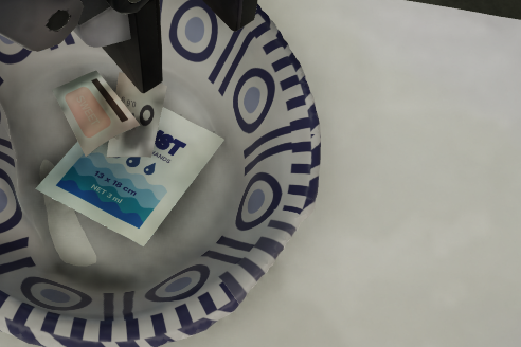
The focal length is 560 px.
Q: More than 51 millimeters wide: is that true of the packet at [86, 106]? (Y/N)
A: N.
